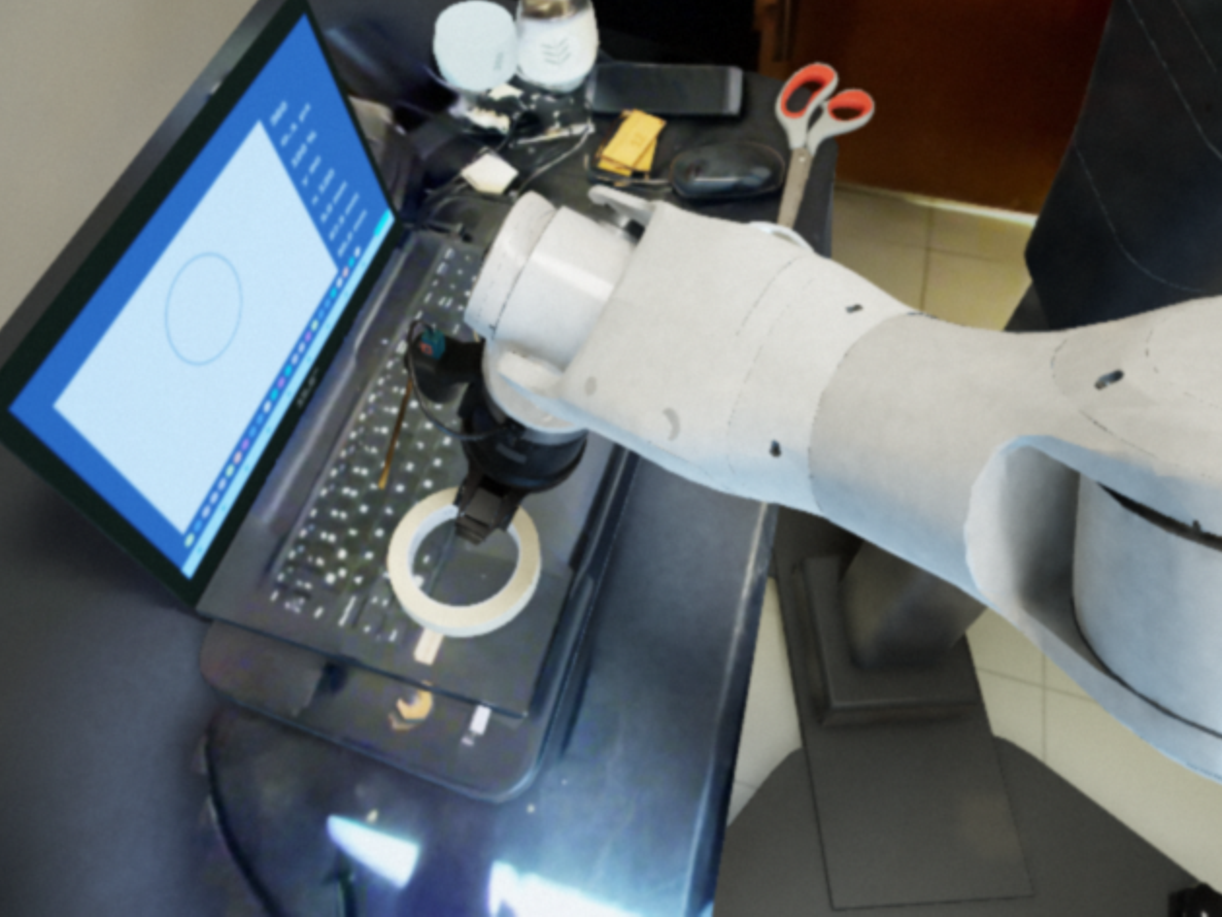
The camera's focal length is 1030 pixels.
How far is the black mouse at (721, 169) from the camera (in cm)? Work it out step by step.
Actual size ≈ 10.7 cm
Edge pixels: (670, 169), (784, 169)
Size in the image = 784 - 670 = 114 px
Depth = focal length · actual size / size in the image = 1030 · 10.7 / 114 = 96.7 cm
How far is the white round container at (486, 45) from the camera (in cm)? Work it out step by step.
Actual size ≈ 9.0 cm
Edge pixels: (471, 2), (479, 91)
Size in the image = √((479 - 471)² + (91 - 2)²) = 89 px
Depth = focal length · actual size / size in the image = 1030 · 9.0 / 89 = 104.2 cm
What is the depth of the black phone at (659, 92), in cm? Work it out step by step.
Actual size ≈ 15.8 cm
Edge pixels: (584, 92), (742, 92)
Size in the image = 742 - 584 = 158 px
Depth = focal length · actual size / size in the image = 1030 · 15.8 / 158 = 103.0 cm
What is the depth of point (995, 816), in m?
1.34
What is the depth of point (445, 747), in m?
0.67
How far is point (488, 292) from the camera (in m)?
0.48
